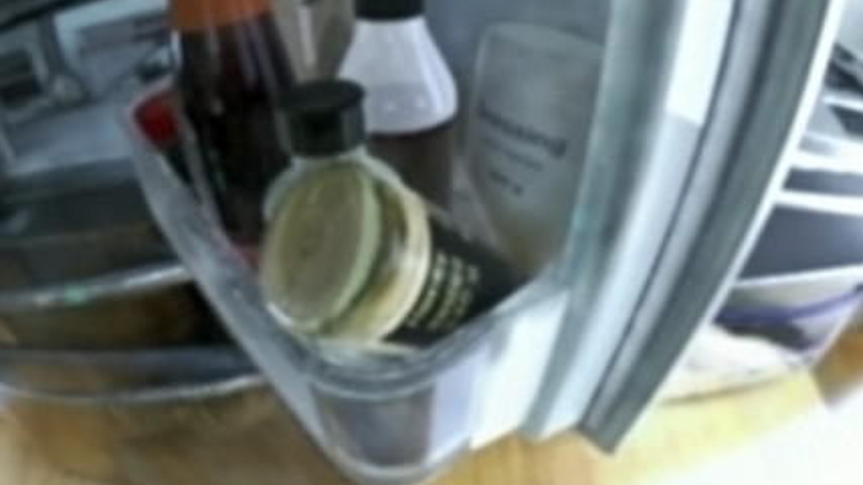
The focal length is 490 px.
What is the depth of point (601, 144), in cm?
12.9
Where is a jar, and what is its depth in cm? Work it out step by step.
Pixel: (409, 292)
Edge pixels: (340, 345), (428, 202)
Apparent span = √((428 - 340)² + (345 - 202)²) = 168 px
Actual span ≈ 5.4 cm
Distance from the camera = focal length · actual span / apparent span = 490 · 5.4 / 168 = 15.8 cm
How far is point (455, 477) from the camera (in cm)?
111.6
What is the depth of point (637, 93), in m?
0.112
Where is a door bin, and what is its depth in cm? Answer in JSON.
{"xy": [413, 431], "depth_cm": 17.2}
